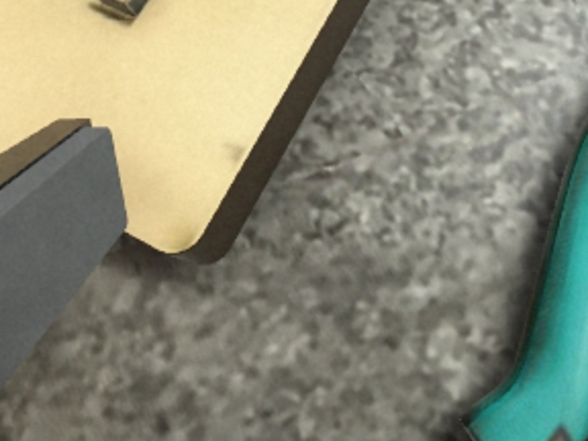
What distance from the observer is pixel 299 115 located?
0.458 feet

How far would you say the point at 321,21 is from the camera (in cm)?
12.7

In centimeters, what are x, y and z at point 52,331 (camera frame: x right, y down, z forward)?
(-5.3, 2.4, 14.7)

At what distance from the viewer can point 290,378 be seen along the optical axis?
0.444ft

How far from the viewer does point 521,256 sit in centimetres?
13.0

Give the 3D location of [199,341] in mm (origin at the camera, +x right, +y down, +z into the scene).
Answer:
(-20, 26, 140)

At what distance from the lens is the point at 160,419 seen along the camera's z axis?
5.48 inches

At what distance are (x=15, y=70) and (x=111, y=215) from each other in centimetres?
7.7

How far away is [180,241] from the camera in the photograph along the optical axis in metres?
0.124

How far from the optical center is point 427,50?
0.466 ft

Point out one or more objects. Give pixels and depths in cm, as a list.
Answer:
- teal handled diagonal cutters [527,431]: 11.1 cm
- bent metal strip [133,7]: 13.2 cm

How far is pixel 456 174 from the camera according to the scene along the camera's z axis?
0.446ft

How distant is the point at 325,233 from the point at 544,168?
0.052 meters
